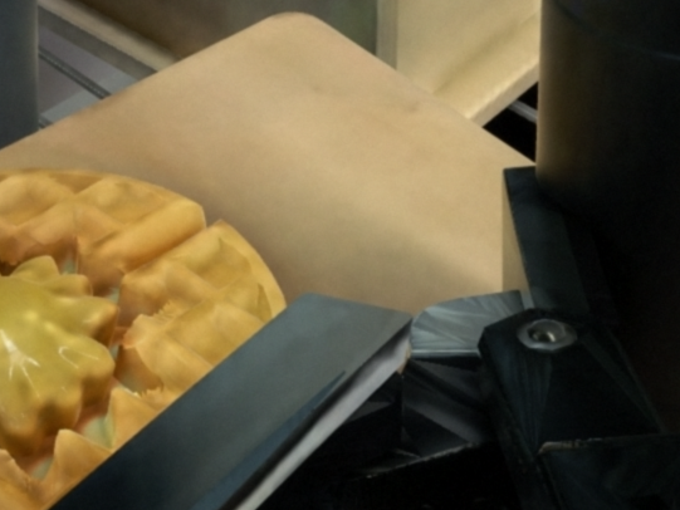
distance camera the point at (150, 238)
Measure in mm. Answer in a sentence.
Its depth is about 201 mm.
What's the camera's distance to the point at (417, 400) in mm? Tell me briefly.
129 mm, roughly.
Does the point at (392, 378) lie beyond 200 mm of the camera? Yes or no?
no
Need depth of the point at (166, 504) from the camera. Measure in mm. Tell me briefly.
Approximately 101 mm.
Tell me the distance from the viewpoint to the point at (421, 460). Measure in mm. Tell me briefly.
121 mm.
